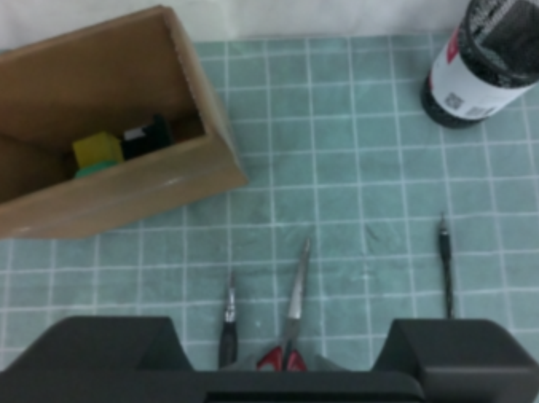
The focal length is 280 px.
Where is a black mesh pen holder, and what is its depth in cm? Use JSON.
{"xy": [474, 97], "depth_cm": 24.8}
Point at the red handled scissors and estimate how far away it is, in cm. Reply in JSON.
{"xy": [276, 357], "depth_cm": 27.1}
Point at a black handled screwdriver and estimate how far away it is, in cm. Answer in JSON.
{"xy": [227, 332], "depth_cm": 26.8}
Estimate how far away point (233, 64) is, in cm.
32.0
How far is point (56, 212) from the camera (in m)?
0.20
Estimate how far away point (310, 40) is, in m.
0.32
